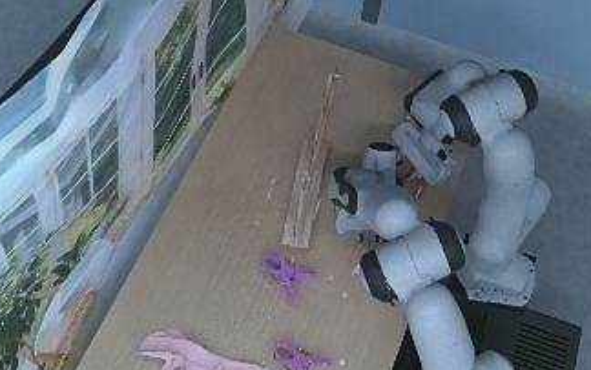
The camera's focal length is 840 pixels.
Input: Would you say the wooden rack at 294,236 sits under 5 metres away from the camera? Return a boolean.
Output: True
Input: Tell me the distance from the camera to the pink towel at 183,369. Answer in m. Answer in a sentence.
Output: The range from the camera to the pink towel at 183,369 is 2.12 metres.
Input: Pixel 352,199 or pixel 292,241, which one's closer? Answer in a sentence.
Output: Between pixel 292,241 and pixel 352,199, the one that comes first in depth is pixel 352,199.
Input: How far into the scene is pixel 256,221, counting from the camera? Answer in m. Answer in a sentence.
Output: The depth of pixel 256,221 is 2.31 metres.
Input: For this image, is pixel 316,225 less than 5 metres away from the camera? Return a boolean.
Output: True
